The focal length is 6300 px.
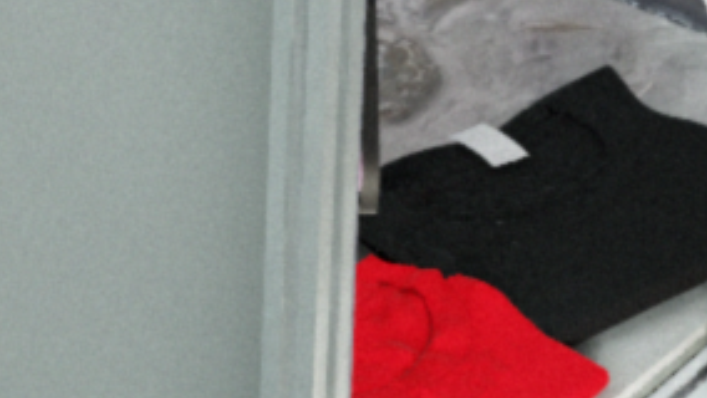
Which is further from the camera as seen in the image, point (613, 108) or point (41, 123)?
point (613, 108)

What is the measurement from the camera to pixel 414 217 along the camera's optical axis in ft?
13.202

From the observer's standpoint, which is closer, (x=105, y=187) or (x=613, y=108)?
(x=105, y=187)

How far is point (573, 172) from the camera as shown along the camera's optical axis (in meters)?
4.080

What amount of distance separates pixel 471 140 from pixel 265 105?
123.4 centimetres

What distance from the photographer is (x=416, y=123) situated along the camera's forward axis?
13.626ft

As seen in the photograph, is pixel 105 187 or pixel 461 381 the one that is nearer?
pixel 105 187

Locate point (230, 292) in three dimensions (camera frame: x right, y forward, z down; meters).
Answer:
(-0.057, 2.931, 0.043)

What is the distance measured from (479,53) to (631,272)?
299 mm

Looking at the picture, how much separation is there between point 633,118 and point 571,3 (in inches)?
6.89

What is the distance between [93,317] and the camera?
9.820 ft

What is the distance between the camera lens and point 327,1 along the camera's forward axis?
2774mm

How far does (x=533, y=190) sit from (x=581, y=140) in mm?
69

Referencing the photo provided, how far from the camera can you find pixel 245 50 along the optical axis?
2854 millimetres

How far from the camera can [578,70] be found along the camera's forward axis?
165.92 inches

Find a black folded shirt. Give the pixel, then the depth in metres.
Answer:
(578, 195), 4.058 metres

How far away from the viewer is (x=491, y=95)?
4.185 m

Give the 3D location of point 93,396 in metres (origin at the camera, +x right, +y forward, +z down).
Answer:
(-0.125, 3.019, 0.095)
